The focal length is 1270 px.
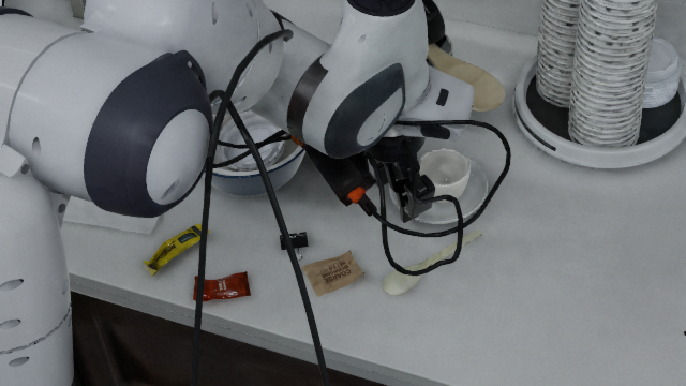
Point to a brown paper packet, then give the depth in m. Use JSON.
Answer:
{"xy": [326, 280], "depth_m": 1.490}

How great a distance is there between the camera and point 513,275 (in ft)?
4.871

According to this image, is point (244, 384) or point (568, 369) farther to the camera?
point (244, 384)

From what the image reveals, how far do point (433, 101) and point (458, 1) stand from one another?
50.7 centimetres

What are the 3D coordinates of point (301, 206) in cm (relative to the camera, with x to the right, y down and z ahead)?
(-5.1, 1.7, 158.0)

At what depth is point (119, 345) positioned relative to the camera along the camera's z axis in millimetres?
1660

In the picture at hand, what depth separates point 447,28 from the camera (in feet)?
5.890

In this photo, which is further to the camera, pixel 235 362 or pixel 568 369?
pixel 235 362

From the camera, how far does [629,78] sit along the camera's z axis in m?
1.505

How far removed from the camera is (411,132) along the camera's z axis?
4.324 feet

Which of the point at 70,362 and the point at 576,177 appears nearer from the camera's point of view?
the point at 70,362

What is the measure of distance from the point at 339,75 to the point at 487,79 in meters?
0.379

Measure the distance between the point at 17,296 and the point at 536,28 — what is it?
108.5 cm

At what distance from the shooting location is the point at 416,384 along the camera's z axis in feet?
4.625

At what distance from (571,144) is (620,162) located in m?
0.063

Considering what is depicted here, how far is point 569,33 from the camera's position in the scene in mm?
1555

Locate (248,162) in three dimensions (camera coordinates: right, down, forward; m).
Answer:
(-0.120, -0.039, 1.604)

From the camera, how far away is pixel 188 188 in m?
0.862
